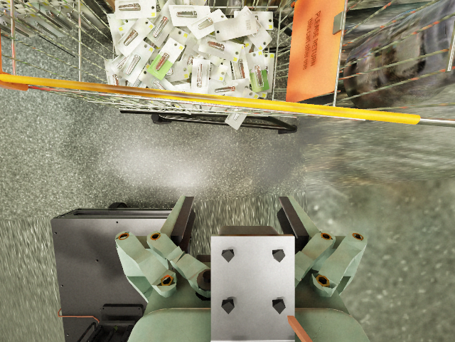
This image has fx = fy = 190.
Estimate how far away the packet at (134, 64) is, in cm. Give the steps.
Physical span ≈ 12.1 cm
Edges: (125, 79), (147, 43)
Apparent span = √((147 - 125)² + (79 - 43)²) = 42 px
Depth = focal length × physical span / apparent span = 190 × 12.1 / 42 = 54.7 cm
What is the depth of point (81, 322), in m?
0.791
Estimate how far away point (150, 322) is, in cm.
7.0
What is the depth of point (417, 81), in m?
0.740
